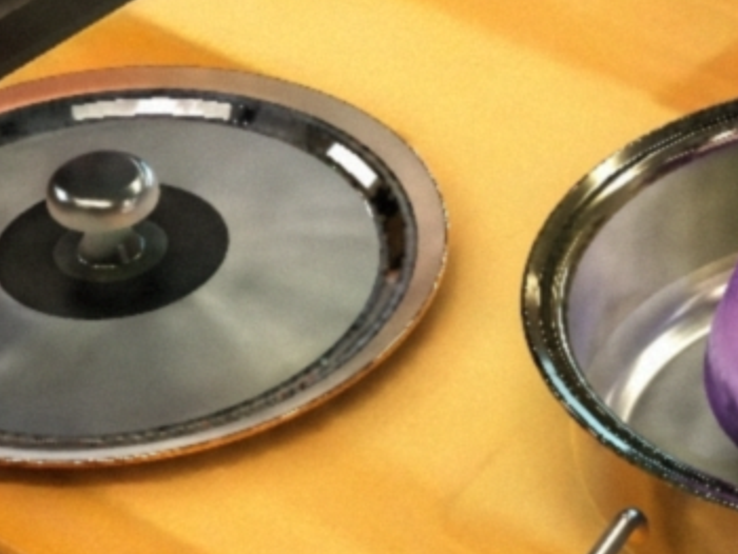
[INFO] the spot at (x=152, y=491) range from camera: 48.8 centimetres
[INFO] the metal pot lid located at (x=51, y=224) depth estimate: 53.3 centimetres
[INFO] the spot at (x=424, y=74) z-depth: 56.9 centimetres
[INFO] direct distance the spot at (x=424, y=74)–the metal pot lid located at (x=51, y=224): 7.2 centimetres
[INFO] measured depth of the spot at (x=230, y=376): 50.4 centimetres
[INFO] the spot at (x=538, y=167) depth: 54.5 centimetres
